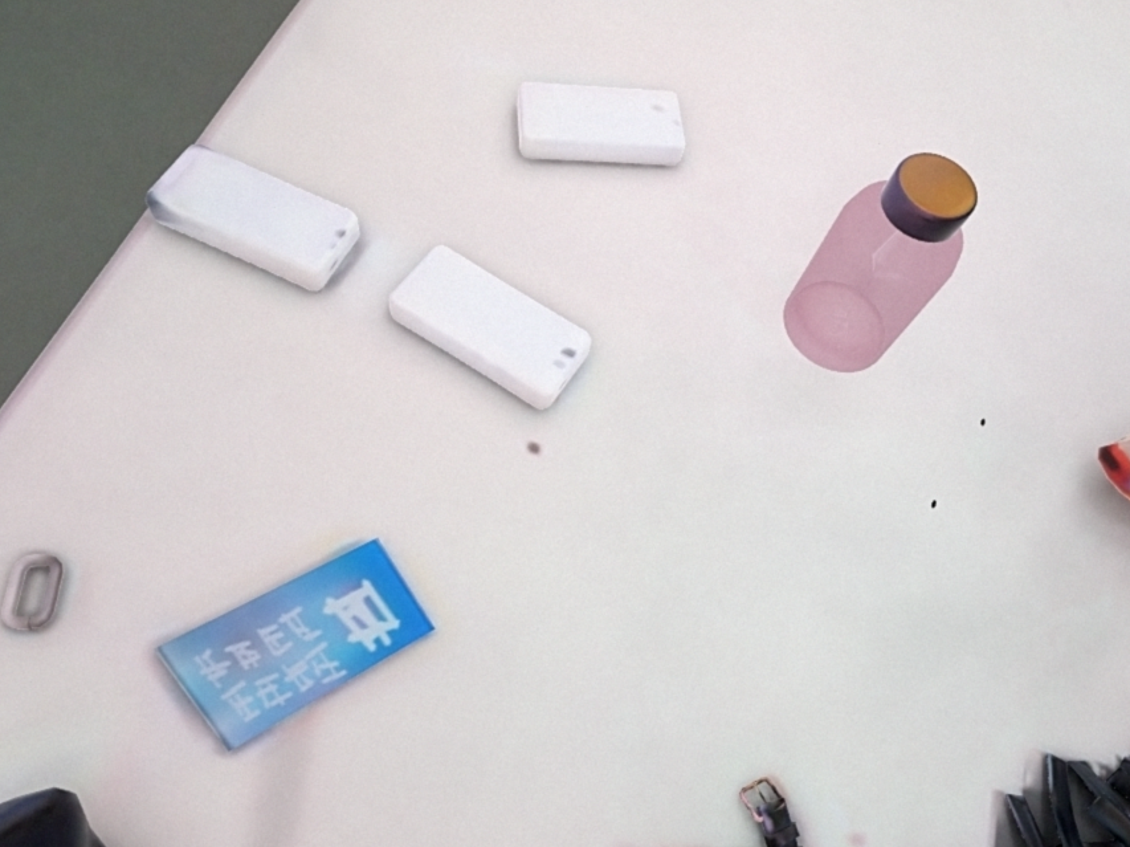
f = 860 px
[INFO] required jaw opening for the white power bank at <305, 224> (centimeters): 7.2
[INFO] the blue paper packet at <276, 666> breadth (centimeters): 7.9
[INFO] the white power bank at <305, 224> max extent (centimeters): 15.3
[INFO] the pink bottle at <841, 330> z distance from camera (centimeters): 68.5
[INFO] depth to the blue paper packet at <276, 666> (centimeters): 56.0
